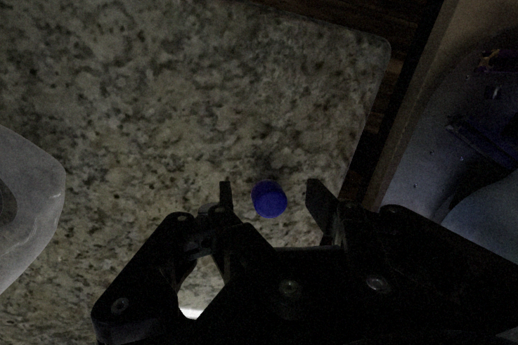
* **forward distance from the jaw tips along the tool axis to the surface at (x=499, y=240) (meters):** 0.034
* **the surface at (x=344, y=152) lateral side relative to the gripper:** right
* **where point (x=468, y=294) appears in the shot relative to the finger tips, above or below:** below
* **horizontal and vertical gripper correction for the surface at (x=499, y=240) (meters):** right: 0.239; down: 0.074
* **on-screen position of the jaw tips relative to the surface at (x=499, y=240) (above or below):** above
